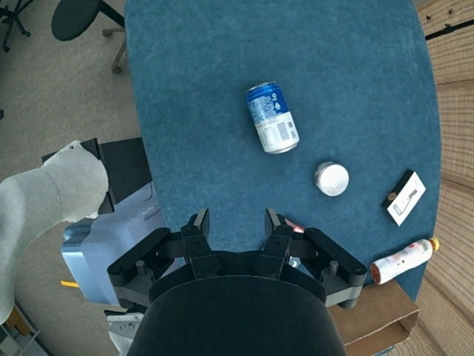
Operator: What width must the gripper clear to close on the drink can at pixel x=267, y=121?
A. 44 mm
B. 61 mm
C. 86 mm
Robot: B
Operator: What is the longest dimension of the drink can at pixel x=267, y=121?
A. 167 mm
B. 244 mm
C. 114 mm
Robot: C
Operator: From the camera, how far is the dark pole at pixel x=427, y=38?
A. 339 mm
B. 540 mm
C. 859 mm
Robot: B
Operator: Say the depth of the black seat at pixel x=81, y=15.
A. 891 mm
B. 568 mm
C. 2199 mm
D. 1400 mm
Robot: B
